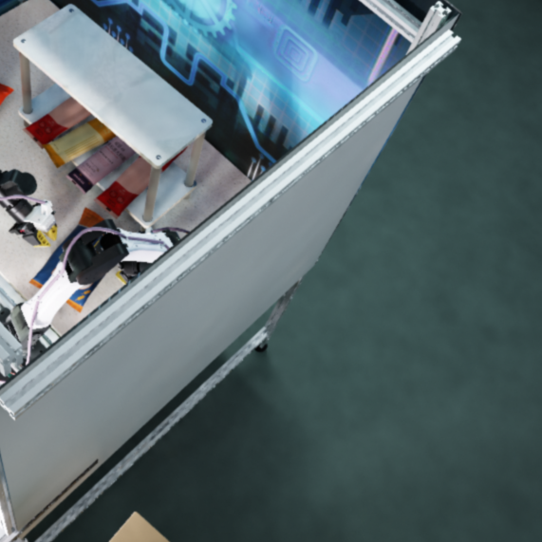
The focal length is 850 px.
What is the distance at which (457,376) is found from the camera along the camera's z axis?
10.348ft

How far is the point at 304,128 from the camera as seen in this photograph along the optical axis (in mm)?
2111

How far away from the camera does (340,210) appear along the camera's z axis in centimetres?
212.4

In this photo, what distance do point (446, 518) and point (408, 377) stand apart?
0.491 metres

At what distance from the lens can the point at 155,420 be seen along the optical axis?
9.303 feet

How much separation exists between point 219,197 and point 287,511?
42.69 inches

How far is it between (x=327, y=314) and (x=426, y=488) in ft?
2.249

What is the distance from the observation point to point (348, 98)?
1.929m

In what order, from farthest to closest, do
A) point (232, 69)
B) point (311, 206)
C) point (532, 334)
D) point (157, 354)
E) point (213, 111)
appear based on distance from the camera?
point (532, 334), point (213, 111), point (232, 69), point (311, 206), point (157, 354)

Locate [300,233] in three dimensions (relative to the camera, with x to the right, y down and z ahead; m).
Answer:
(0.066, -0.086, 1.920)

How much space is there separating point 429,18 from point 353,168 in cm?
39.5

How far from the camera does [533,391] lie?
10.481ft

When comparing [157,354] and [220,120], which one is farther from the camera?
[220,120]

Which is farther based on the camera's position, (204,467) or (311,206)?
(204,467)

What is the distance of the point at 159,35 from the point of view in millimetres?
2293

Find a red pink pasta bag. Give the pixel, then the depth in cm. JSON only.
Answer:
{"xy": [69, 112], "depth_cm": 229.1}

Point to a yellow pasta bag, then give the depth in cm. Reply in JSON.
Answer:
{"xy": [76, 143], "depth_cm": 225.0}

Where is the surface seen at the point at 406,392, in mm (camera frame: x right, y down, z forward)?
(481, 429, 3081)

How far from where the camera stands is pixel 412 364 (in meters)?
3.136
